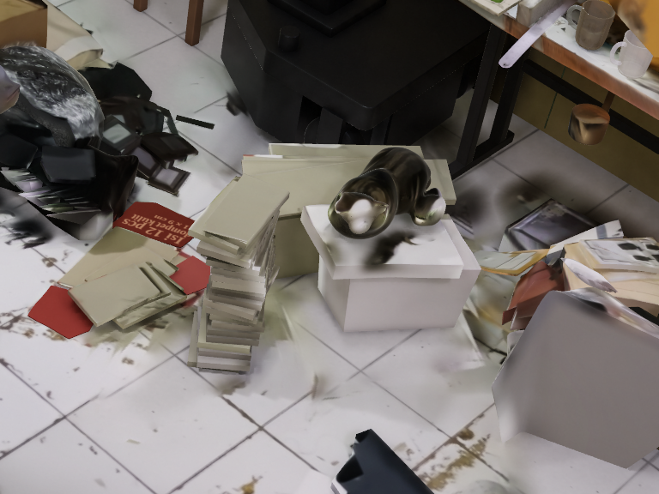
How far into the scene is pixel <393, 100>, counting from the camera? Report lengths in cm. Answer: 419 cm.
Would you say pixel <197, 33> lies more than 1000 cm from where the camera is? Answer: No.
Could you estimate how far pixel <465, 297> is from the camera? Report lengths in cm. Answer: 391 cm.
